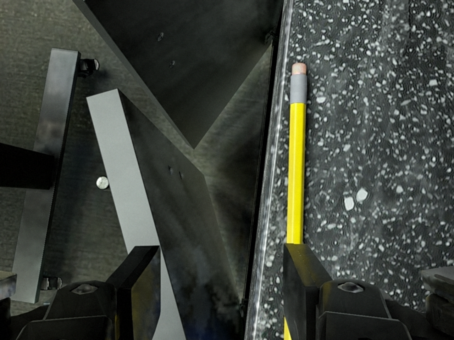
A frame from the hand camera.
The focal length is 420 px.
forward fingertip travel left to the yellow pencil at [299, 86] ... 7.3 cm
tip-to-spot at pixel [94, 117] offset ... 7.6 cm left, 5.2 cm up and 12.0 cm forward
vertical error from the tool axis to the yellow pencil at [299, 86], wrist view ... 6.5 cm up
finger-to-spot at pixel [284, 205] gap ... 7.8 cm
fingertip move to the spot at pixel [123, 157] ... 5.8 cm left, 3.0 cm up and 11.6 cm forward
